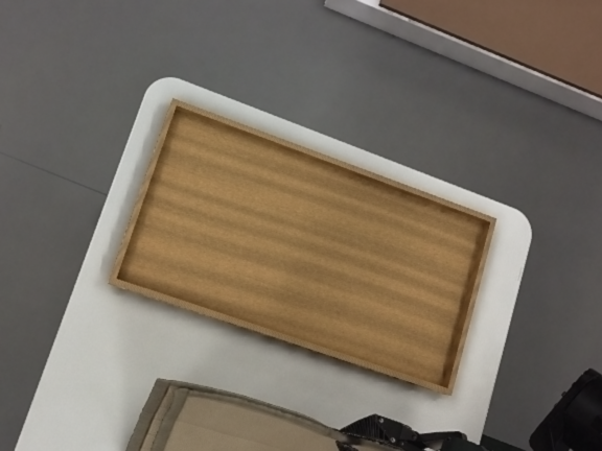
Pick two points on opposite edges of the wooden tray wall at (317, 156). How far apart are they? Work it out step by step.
True size ≈ 48.8 cm
Edges: (171, 102), (495, 223)
Size in the image = √((495 − 171)² + (223 − 102)²) = 346 px
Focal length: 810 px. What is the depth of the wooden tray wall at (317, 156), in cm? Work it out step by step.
Depth = focal length × true size ÷ size in the image = 810 × 48.8 ÷ 346 = 114.2 cm
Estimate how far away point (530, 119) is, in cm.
210.8
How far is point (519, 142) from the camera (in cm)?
209.3
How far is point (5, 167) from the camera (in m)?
1.827
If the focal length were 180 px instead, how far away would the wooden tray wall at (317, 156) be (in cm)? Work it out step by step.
Depth = focal length × true size ÷ size in the image = 180 × 48.8 ÷ 346 = 25.4 cm
